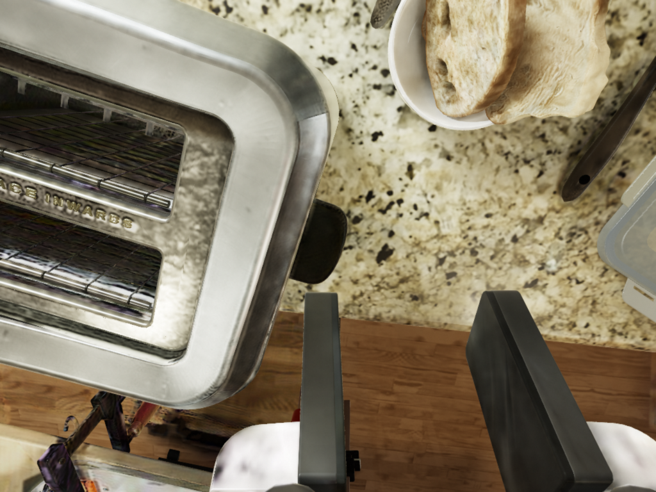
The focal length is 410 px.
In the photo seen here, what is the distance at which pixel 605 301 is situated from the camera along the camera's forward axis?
1.270ft

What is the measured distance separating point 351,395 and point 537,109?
146.2 centimetres

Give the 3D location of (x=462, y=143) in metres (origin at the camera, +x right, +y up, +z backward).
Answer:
(0.112, 0.086, -0.343)

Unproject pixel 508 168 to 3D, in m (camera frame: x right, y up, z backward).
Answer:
(0.154, 0.066, -0.349)

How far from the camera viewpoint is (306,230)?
0.739ft

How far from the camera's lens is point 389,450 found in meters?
1.640

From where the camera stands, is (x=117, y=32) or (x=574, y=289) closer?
(x=117, y=32)

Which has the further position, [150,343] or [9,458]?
[9,458]

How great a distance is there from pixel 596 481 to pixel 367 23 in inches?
12.98

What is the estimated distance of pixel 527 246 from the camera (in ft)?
1.219

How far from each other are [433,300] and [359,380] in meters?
1.224

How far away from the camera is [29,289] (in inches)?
7.63

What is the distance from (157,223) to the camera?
0.179m

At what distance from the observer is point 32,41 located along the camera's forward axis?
146 millimetres

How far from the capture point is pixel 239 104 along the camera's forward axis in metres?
0.150

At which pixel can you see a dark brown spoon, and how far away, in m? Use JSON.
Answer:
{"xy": [630, 104], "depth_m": 0.313}

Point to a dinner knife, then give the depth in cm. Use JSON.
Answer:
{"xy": [381, 8], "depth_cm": 31.0}

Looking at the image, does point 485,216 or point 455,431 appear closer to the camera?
point 485,216

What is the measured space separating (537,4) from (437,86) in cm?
7.8
